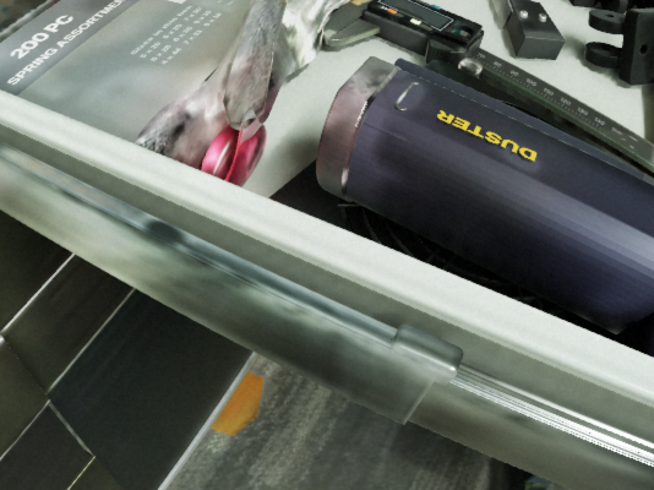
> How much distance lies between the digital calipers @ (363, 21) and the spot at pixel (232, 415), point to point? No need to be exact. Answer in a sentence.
The distance of the digital calipers @ (363, 21) from the spot at pixel (232, 415) is about 81 centimeters.
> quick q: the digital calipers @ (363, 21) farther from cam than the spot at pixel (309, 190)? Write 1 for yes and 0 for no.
1
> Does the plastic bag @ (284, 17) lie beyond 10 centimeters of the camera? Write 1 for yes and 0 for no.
1
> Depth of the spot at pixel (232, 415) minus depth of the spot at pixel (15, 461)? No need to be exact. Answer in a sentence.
Subtracting the depth of the spot at pixel (15, 461) from that of the spot at pixel (232, 415) gives 62 centimeters.
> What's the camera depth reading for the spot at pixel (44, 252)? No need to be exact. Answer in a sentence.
The camera sees the spot at pixel (44, 252) at a depth of 29 centimeters.
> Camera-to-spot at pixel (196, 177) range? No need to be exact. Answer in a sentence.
Seen from the camera, the spot at pixel (196, 177) lies at a depth of 15 centimeters.
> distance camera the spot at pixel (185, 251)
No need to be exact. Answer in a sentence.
By my estimate, the spot at pixel (185, 251) is 15 centimeters from the camera.
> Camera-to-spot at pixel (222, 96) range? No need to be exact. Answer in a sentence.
The estimated depth of the spot at pixel (222, 96) from the camera is 21 centimeters.
